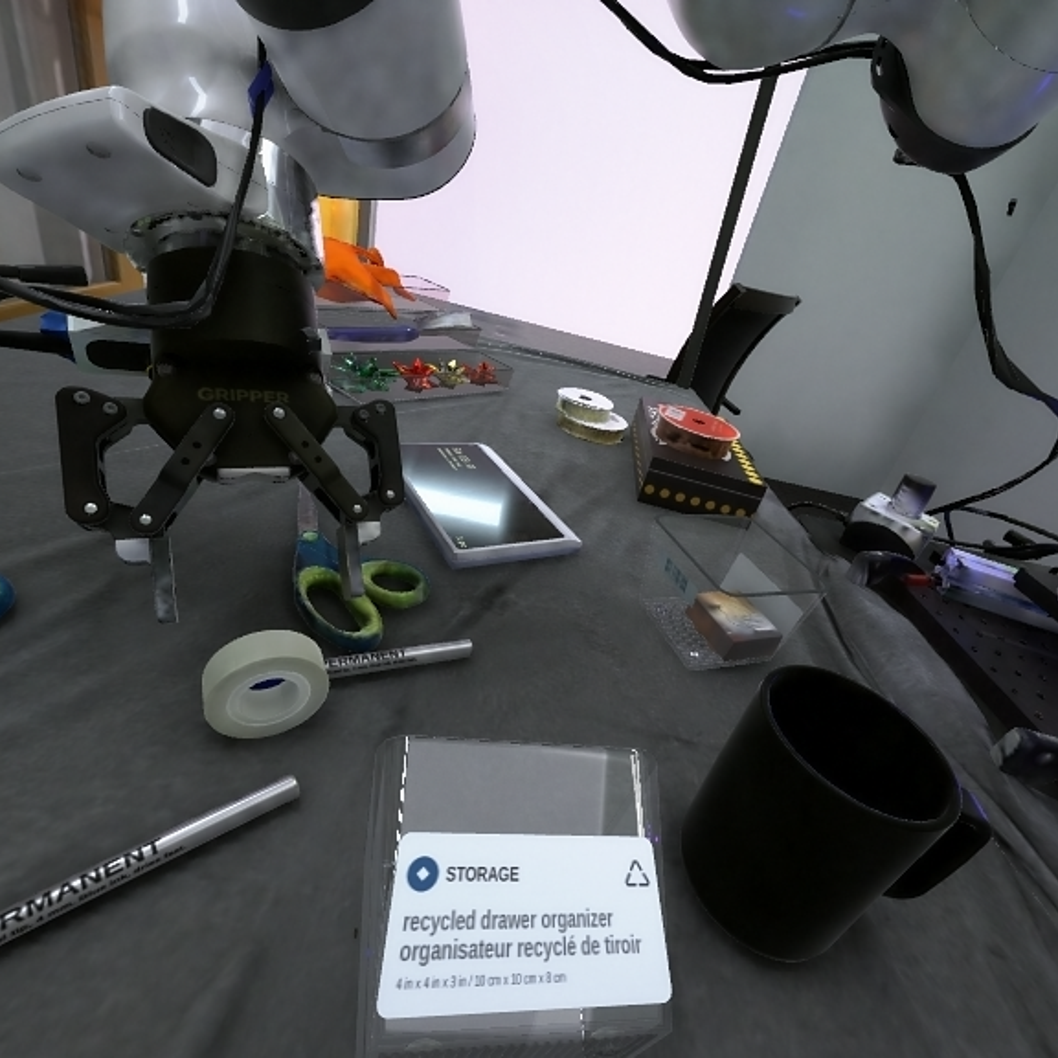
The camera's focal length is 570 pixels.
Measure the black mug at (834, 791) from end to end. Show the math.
True span ≈ 12.5 cm
Edge pixels: (694, 893), (921, 729)
Span in pixels = √((921 − 694)² + (893 − 729)²) = 280 px
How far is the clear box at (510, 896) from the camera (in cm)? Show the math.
True span ≈ 8.8 cm
Edge pixels: (364, 896), (664, 896)
Span in pixels = 664 − 364 = 300 px
Distance = focal length × true span / span in pixels = 570 × 8.8 / 300 = 16.7 cm
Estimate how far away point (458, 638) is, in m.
0.374
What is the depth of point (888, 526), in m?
0.650
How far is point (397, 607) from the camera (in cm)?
37.8
